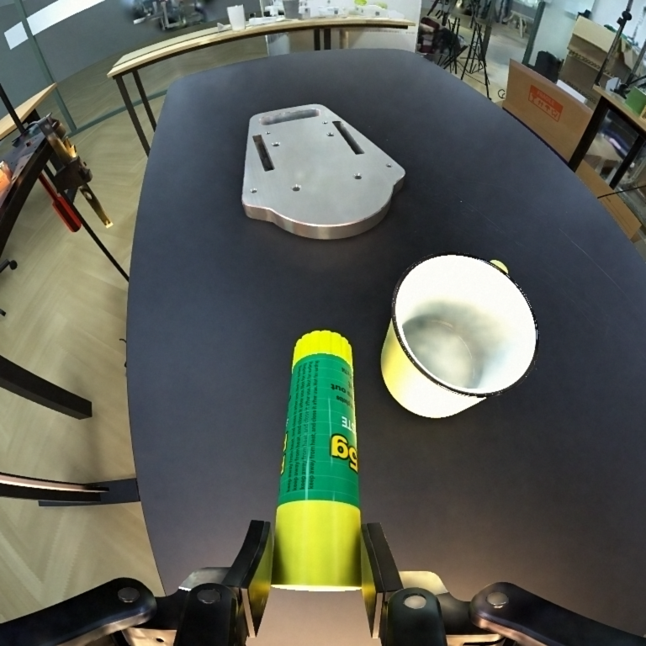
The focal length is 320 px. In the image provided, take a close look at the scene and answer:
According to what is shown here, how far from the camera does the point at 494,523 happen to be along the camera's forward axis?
18.5 centimetres

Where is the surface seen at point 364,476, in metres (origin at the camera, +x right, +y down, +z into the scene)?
(0.030, 0.110, 0.209)

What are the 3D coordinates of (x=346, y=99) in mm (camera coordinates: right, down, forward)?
(41, -398, 470)

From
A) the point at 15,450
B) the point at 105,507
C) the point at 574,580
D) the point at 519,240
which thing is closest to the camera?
the point at 574,580

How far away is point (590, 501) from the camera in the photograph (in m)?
0.180

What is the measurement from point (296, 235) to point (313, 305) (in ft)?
0.276

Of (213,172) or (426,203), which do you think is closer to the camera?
(426,203)

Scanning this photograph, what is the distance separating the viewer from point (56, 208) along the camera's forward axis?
0.429m

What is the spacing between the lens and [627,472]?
185mm

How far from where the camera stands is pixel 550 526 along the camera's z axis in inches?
6.94

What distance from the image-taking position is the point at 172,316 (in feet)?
0.893

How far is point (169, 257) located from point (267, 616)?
340mm

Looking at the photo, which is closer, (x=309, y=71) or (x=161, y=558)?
(x=161, y=558)

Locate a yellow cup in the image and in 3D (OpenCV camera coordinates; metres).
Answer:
(475, 343), at (0.124, 0.017, 0.237)

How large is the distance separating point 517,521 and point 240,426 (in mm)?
234

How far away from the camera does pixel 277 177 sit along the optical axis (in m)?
0.328

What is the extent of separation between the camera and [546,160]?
0.402 m

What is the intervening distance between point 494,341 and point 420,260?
87 millimetres
